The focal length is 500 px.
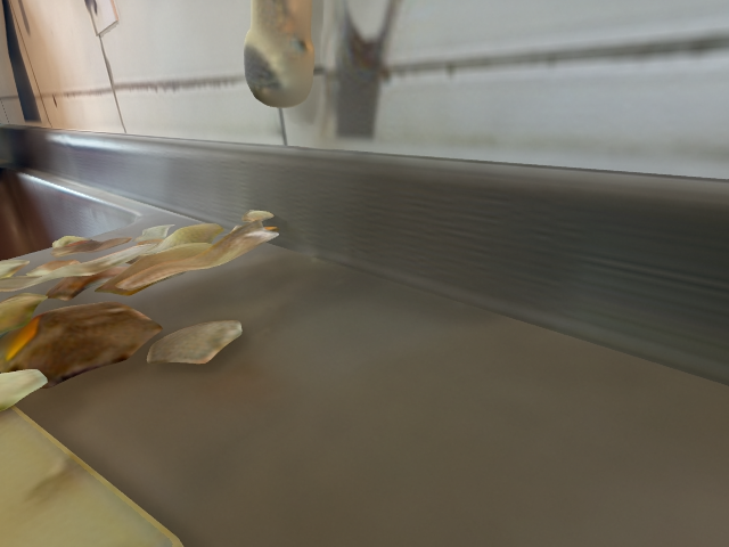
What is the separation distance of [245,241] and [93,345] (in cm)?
9.5

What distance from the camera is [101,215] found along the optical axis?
1.850ft

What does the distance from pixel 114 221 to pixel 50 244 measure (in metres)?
0.386

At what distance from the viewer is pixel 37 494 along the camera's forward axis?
5.44 inches

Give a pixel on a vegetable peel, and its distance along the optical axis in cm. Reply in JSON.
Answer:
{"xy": [74, 286], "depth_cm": 28.6}

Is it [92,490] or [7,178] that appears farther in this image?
[7,178]

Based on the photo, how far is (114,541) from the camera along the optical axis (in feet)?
0.398

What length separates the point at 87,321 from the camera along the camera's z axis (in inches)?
8.95

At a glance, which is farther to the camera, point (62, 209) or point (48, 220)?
point (48, 220)

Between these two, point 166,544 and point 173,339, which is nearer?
point 166,544

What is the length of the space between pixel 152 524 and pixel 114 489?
0.020m

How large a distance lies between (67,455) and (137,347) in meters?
0.075

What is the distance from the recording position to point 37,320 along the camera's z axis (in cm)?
22.4

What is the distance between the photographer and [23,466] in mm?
149

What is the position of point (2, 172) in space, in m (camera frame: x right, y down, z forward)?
(-0.649, -0.181, 0.900)

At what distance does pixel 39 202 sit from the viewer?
2.563 ft

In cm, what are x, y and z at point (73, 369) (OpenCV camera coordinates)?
(-12.0, 4.0, 20.7)

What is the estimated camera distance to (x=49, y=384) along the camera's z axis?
0.202 metres
